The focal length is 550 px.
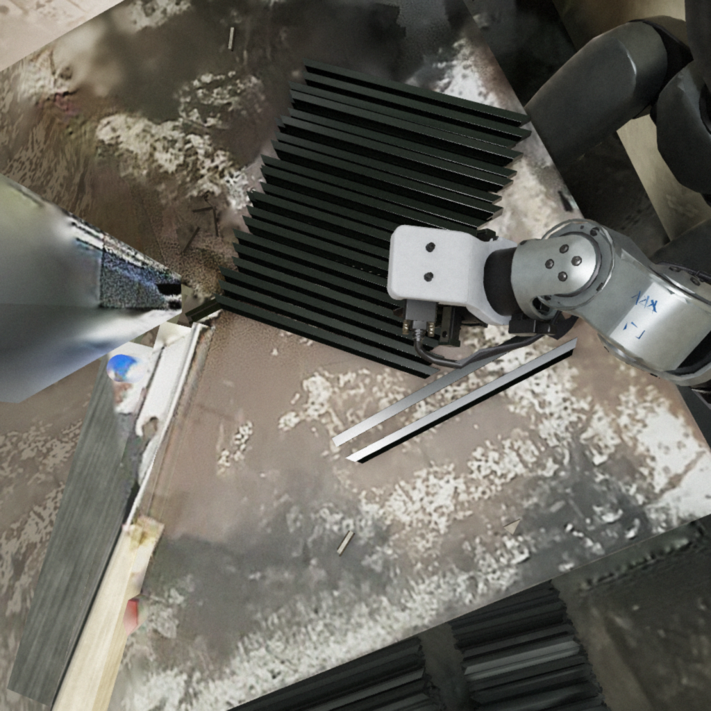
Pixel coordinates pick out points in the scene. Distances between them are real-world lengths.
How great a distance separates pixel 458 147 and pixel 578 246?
9.51 inches

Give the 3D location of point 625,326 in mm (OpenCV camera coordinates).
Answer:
(148, -16, 301)

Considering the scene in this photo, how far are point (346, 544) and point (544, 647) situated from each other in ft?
2.68

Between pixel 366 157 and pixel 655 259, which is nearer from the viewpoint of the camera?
pixel 366 157

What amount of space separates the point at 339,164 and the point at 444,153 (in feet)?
0.33

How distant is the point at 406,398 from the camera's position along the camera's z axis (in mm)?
516

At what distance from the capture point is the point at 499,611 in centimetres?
117.8

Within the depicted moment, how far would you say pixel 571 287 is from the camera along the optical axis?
33.2cm

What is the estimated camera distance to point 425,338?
0.52 metres

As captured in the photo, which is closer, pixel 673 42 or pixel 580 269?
pixel 580 269

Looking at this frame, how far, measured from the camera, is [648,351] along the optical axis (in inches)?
11.78

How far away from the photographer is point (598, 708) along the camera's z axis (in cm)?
104.9

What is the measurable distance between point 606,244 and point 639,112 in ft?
1.28

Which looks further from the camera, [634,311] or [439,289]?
[439,289]

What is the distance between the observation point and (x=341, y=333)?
54.0 centimetres

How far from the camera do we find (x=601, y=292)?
32.0 centimetres

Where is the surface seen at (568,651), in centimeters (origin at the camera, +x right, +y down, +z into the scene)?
(42.7, 59.4, 110.4)
